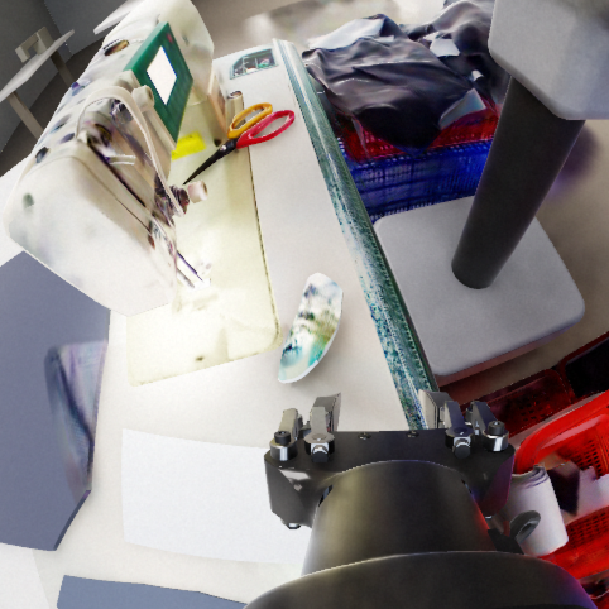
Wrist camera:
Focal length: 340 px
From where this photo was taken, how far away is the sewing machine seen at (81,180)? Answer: The scene depth at the sewing machine seen at (81,180) is 0.151 m.
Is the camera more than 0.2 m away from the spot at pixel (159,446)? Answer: Yes.
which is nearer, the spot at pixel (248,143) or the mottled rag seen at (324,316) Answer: Of the spot at pixel (248,143) and the mottled rag seen at (324,316), the one in front from the camera's view is the mottled rag seen at (324,316).
